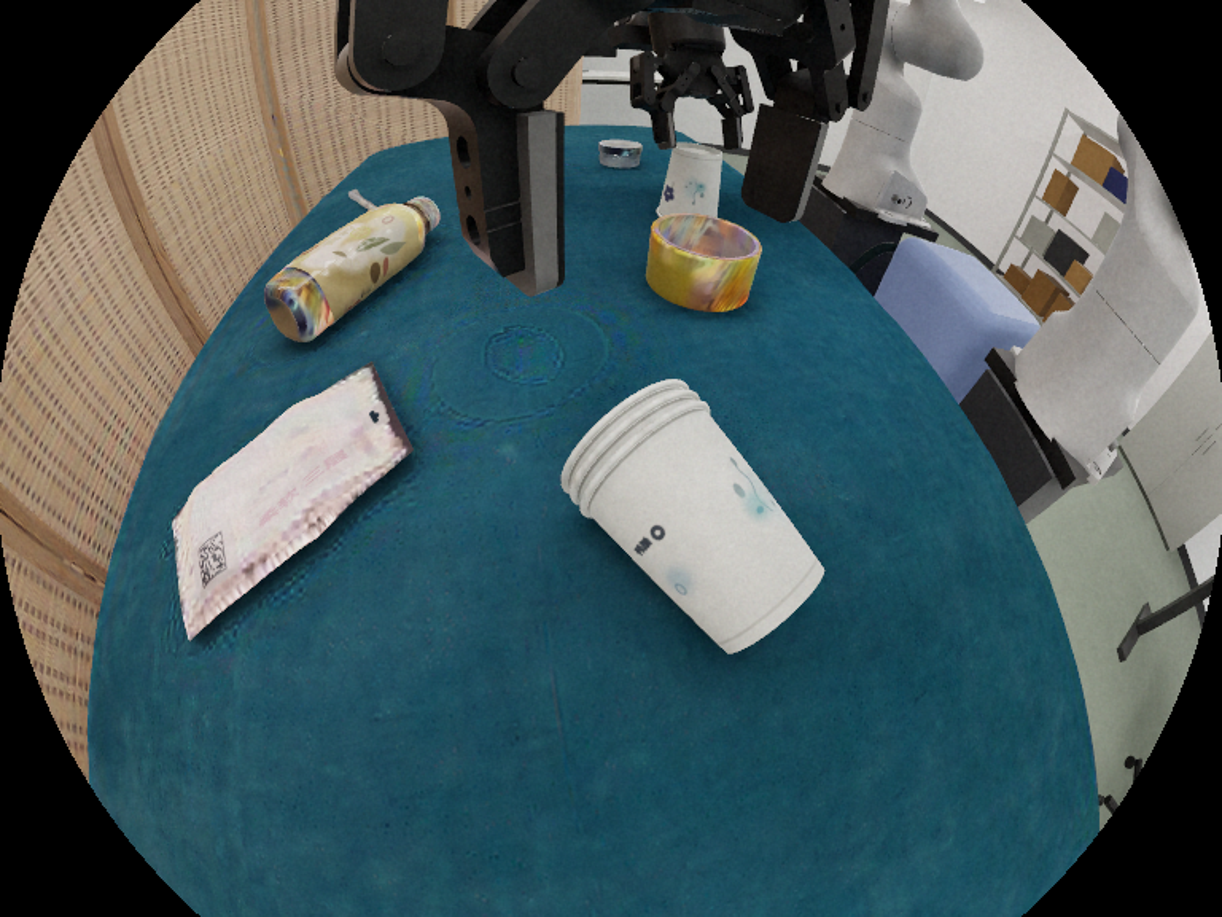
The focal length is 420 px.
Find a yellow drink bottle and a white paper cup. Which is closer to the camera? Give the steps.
Yellow drink bottle: pixel (360, 268), depth: about 28.1 cm
White paper cup: pixel (751, 545), depth: about 14.0 cm
Comparison: 14.0 < 28.1
Closer to the camera: white paper cup
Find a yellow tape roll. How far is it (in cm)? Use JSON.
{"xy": [696, 269], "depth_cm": 28.4}
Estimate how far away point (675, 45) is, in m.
0.265
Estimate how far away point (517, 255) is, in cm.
7.3
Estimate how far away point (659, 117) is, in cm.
30.7
